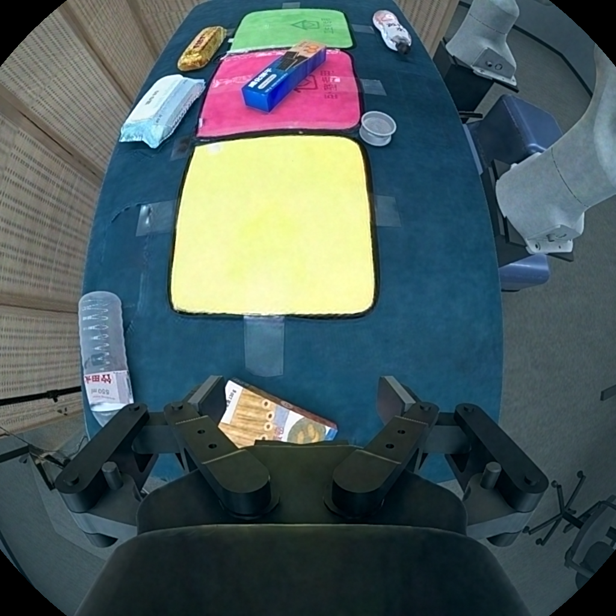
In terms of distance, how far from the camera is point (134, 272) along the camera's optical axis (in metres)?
0.357

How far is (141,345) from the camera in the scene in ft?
1.136

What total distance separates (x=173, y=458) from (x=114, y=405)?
0.400 feet

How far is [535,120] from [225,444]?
2.628 feet

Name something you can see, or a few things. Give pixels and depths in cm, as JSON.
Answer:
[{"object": "green cloth", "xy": [287, 21], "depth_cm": 41.9}, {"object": "yellow cloth", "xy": [317, 249], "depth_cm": 35.5}, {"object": "pink cloth", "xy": [217, 115], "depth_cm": 38.1}, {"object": "clear water bottle", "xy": [104, 374], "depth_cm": 28.2}, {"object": "golden snack pack", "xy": [203, 44], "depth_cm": 36.2}]

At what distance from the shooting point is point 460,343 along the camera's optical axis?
34.6cm

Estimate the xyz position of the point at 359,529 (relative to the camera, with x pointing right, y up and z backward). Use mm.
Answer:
(6, -25, -23)

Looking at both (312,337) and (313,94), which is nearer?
(312,337)

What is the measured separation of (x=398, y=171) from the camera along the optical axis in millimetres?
371

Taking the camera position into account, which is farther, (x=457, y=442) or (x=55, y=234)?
(x=55, y=234)

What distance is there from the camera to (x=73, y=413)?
2.658ft

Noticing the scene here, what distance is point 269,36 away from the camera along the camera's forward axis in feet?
1.345

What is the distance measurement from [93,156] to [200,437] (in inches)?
42.99

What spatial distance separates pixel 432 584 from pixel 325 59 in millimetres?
661

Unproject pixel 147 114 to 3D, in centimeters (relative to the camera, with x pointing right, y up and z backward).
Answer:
(-28.6, 34.4, -33.1)

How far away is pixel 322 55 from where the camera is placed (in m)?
0.372

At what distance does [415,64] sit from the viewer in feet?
1.322

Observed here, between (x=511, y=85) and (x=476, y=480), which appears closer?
(x=476, y=480)
